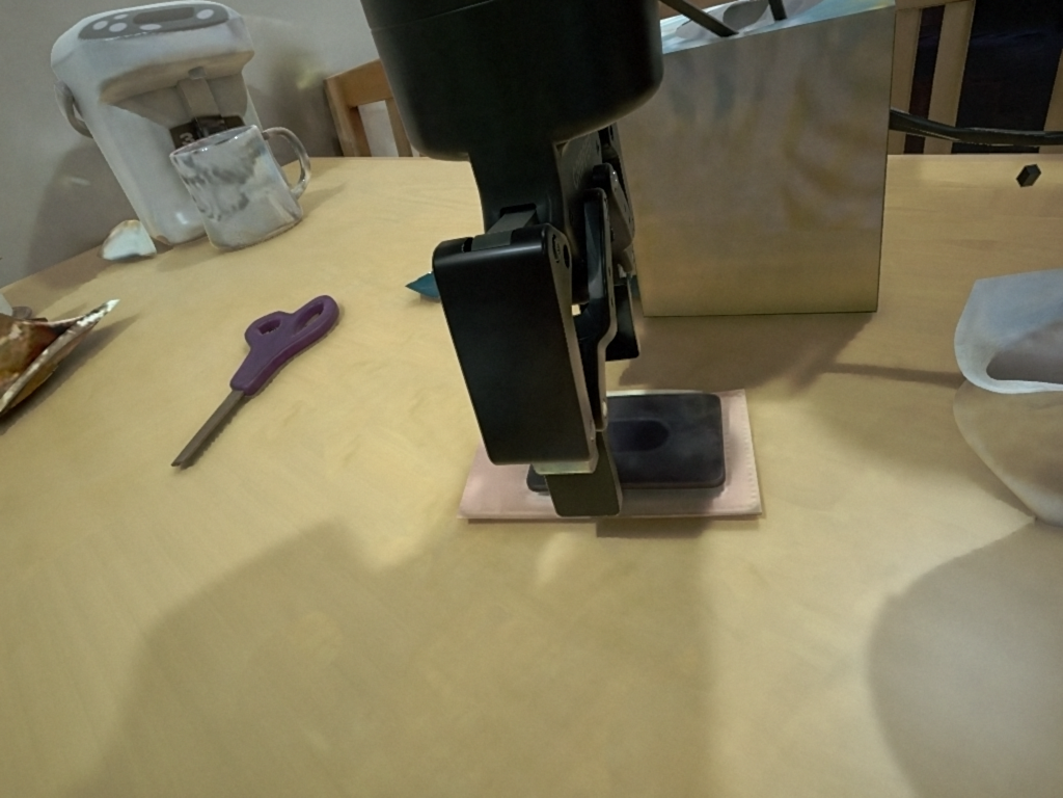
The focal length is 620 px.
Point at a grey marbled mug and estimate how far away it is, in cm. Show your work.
Position in the image: (237, 183)
Opposite edges: (196, 206), (307, 153)
Span in the image = √((307 − 196)² + (206 − 153)²) = 123 px
True span ≈ 13.8 cm
Distance = focal length × true span / span in the image = 620 × 13.8 / 123 = 69.6 cm
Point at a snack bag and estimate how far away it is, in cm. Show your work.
Position in the image: (30, 361)
Opposite edges: (16, 317), (62, 360)
Span in the image = √((62 − 16)² + (360 − 317)²) = 63 px
True span ≈ 4.9 cm
Distance = focal length × true span / span in the image = 620 × 4.9 / 63 = 48.2 cm
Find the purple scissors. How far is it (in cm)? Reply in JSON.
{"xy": [255, 368], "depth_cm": 39.8}
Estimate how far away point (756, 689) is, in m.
0.172
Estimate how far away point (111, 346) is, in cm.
52.9
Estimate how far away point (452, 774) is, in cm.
17.4
